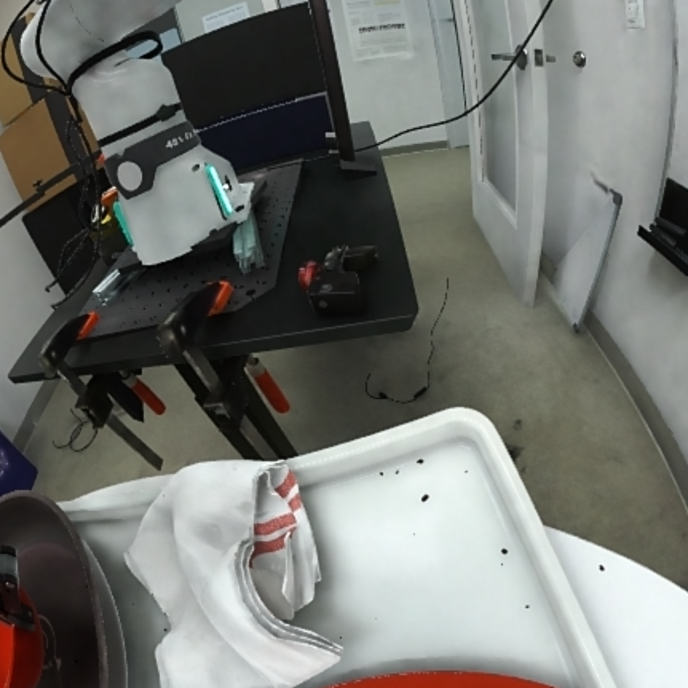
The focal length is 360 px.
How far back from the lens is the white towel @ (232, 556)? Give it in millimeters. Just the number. 172
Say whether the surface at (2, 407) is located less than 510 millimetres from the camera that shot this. no
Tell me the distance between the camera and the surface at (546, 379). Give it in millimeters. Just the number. 1090
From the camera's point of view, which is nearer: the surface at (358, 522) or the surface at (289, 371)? surface at (358, 522)
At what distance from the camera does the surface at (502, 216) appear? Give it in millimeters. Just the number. 1402
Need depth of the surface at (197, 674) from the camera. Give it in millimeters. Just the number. 155
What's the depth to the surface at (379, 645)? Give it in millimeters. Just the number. 172
